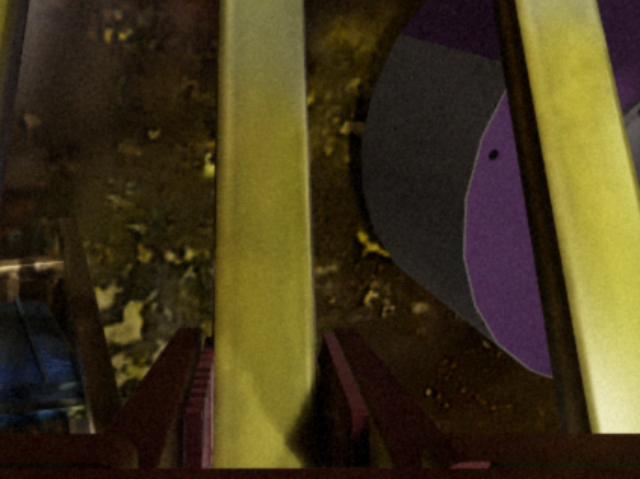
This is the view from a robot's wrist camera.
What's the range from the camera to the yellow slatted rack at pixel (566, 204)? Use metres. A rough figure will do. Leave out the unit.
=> 0.14
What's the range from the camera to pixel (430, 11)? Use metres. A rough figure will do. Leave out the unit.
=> 1.06
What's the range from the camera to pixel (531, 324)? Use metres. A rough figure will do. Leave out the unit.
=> 1.02
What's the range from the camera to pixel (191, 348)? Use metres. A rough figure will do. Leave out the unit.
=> 0.12
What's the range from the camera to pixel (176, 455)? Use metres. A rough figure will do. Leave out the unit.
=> 0.10
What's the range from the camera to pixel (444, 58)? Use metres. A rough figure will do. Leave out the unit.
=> 0.98
